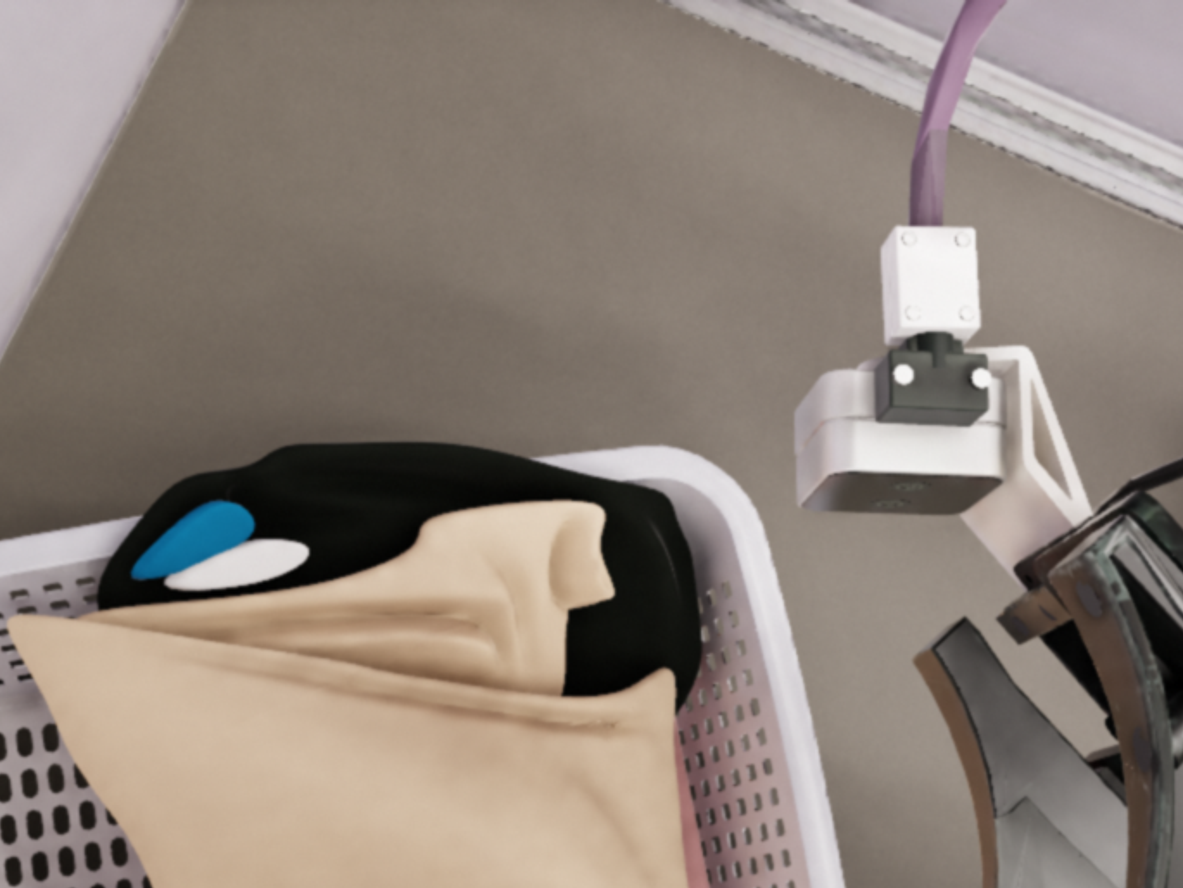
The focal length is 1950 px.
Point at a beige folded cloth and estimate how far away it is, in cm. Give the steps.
Pixel: (458, 859)
Opposite edges: (96, 793), (673, 742)
Size in the image = sqrt((673 - 96)^2 + (793 - 742)^2) = 579 px
Actual size ≈ 20.1 cm
Depth = focal length * actual size / size in the image = 1950 * 20.1 / 579 = 67.7 cm
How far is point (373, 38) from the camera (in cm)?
84.2
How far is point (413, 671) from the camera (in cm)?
67.6
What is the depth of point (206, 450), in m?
0.788
